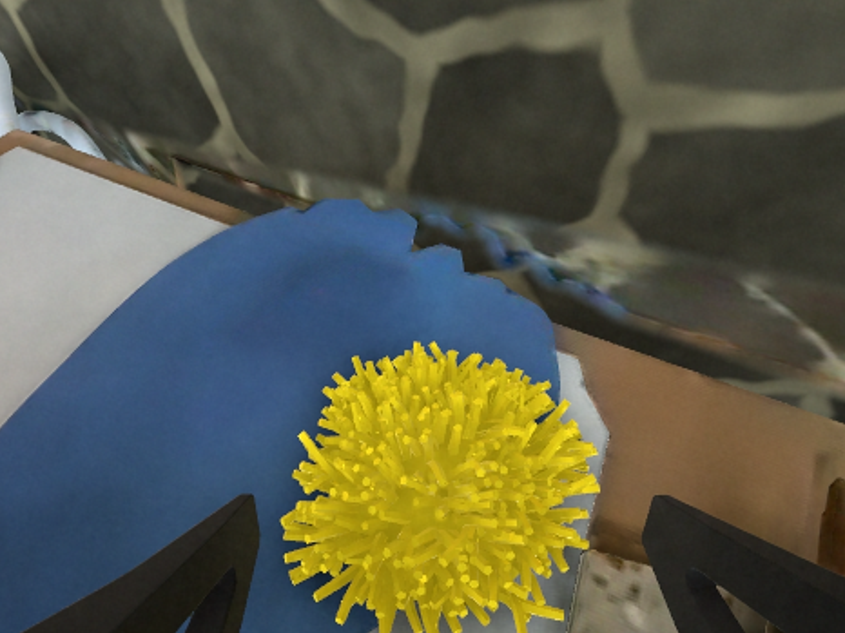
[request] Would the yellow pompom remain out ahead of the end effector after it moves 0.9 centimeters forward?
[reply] yep
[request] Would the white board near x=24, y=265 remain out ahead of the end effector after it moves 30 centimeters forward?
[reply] nope
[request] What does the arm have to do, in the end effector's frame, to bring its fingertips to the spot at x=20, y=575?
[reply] left by 13.7 centimeters / down by 5.1 centimeters / forward by 2.6 centimeters
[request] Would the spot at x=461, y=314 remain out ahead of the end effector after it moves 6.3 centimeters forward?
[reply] yep
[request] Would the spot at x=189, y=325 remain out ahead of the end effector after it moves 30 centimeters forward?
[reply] nope
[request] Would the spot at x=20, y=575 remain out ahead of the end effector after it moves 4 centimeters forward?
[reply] nope
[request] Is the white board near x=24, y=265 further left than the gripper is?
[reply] yep
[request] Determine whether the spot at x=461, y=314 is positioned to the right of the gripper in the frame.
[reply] yep
